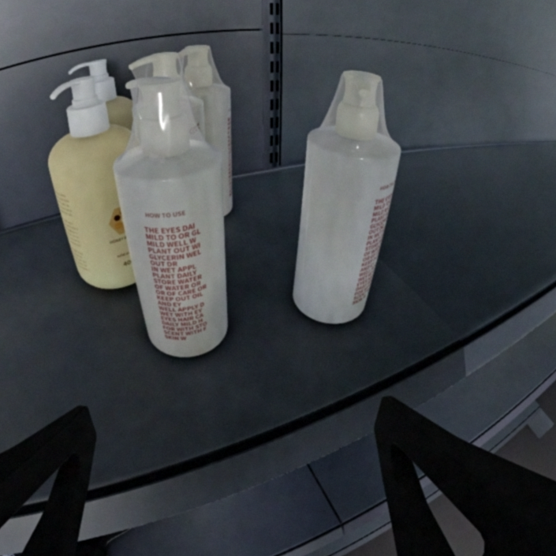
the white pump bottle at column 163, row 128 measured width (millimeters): 56
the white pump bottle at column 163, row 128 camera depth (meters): 0.17
